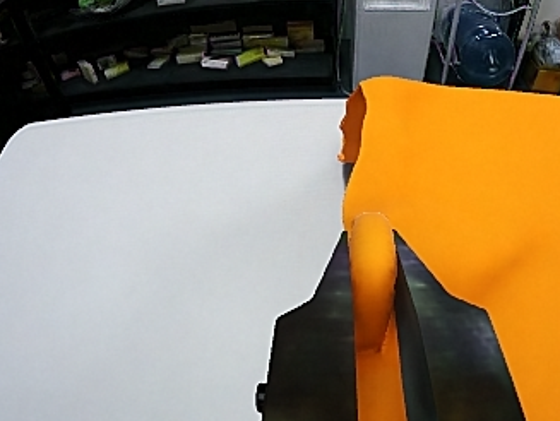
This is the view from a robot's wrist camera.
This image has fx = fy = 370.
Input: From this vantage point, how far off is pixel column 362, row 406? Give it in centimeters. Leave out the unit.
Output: 8.5
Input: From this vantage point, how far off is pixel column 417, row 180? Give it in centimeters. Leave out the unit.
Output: 11.4
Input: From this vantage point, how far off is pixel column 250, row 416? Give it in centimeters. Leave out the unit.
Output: 20.0
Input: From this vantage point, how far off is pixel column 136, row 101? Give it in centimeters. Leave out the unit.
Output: 165.5
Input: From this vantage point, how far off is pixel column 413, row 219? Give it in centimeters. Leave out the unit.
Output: 9.9
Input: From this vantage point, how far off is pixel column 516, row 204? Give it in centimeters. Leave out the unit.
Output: 10.6
